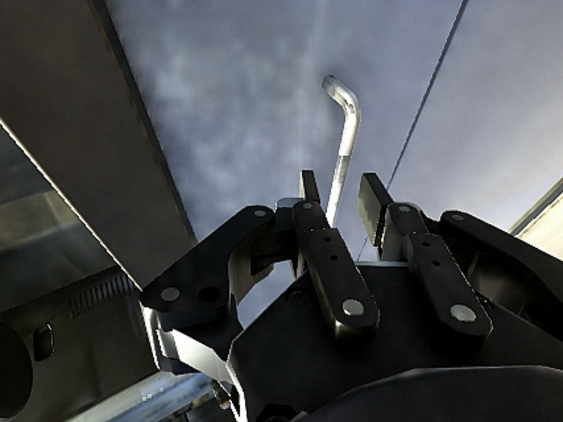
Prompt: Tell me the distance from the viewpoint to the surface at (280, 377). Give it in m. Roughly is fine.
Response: 0.07

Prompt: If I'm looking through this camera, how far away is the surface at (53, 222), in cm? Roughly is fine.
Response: 45

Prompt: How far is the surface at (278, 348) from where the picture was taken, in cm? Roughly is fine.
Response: 7

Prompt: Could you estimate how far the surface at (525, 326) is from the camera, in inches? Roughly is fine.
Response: 3

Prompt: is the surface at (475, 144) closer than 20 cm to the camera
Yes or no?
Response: no

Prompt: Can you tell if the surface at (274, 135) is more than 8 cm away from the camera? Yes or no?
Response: yes

